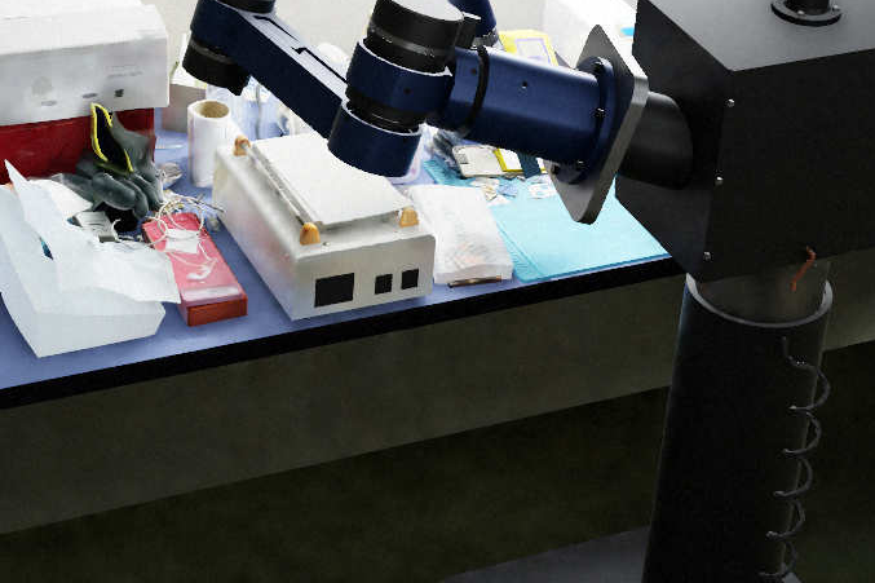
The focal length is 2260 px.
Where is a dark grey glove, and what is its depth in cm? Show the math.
Pixel: (122, 158)
Edges: (111, 119), (127, 231)
Apparent size = sqrt((127 - 111)^2 + (231 - 119)^2) = 113 px
Real size ≈ 14.2 cm
Distance = focal length * real size / apparent size = 2260 * 14.2 / 113 = 284.0 cm
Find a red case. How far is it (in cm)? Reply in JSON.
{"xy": [219, 286], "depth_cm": 270.9}
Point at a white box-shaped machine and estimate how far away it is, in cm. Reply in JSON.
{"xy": [282, 259], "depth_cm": 269.7}
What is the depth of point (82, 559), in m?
3.45
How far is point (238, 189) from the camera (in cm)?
280.4
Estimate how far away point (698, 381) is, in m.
2.45
